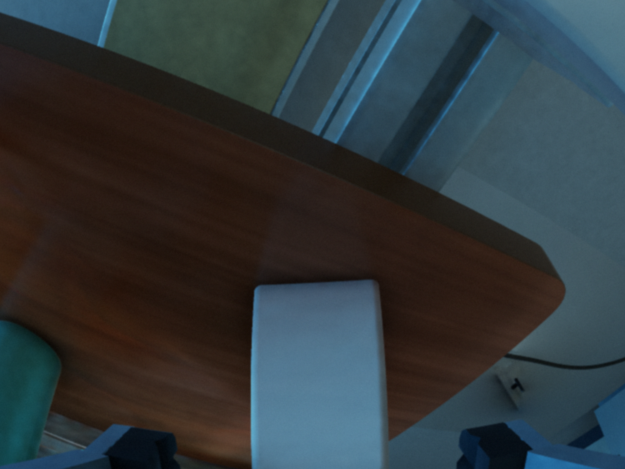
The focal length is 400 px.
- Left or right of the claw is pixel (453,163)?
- right
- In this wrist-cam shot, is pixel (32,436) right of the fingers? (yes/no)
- no
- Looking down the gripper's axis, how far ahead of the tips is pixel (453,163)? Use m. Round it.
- 0.03 m
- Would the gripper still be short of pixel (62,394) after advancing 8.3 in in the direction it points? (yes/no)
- no
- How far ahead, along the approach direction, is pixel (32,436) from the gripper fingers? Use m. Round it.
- 0.03 m
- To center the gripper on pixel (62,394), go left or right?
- left
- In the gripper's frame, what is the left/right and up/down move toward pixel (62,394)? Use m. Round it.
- 0.13 m left / 0.03 m down
